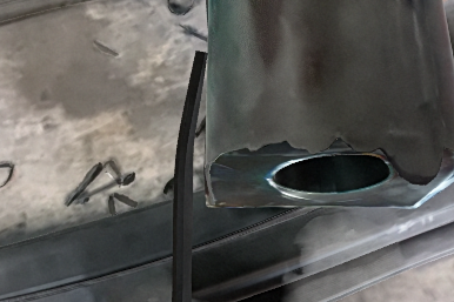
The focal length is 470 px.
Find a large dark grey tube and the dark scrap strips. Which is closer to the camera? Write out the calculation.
Large dark grey tube: at (364, 109), depth ≈ 21.4 cm
Dark scrap strips: at (94, 173), depth ≈ 117.2 cm
Depths: 21.4 < 117.2
Closer to the camera: large dark grey tube
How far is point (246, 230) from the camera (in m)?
0.916
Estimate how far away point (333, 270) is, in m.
0.947
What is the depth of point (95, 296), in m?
0.886
